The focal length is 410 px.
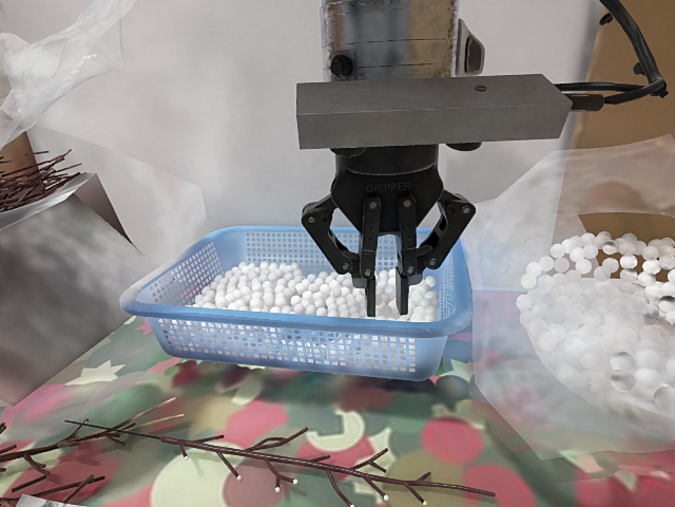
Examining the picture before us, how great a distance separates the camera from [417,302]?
38.6cm

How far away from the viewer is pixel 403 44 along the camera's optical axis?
0.770 ft

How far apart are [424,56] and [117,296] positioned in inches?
13.89

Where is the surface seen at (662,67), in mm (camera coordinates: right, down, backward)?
(271, -155, -344)

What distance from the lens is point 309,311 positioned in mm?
389

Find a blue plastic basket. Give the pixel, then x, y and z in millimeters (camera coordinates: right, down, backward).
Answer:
(429, 346), at (64, 64, -285)

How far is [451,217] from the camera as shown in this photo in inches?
12.26

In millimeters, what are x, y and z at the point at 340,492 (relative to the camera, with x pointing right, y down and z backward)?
(1, 131, -227)

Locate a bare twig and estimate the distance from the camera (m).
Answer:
(104,433), 0.268 m

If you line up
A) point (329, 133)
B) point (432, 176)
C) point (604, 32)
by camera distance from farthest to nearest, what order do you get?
point (604, 32), point (432, 176), point (329, 133)

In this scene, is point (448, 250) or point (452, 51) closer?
point (452, 51)

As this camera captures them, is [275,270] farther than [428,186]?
Yes

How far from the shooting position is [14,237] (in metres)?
0.28

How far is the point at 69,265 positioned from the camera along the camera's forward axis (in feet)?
1.11

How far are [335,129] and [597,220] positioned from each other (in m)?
0.32

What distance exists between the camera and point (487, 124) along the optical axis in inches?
7.94

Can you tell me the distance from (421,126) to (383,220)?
0.387 feet

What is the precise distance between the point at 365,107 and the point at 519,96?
0.08 metres

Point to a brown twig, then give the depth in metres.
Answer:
(251, 454), 0.249 metres

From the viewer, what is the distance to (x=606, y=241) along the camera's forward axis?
1.248 feet
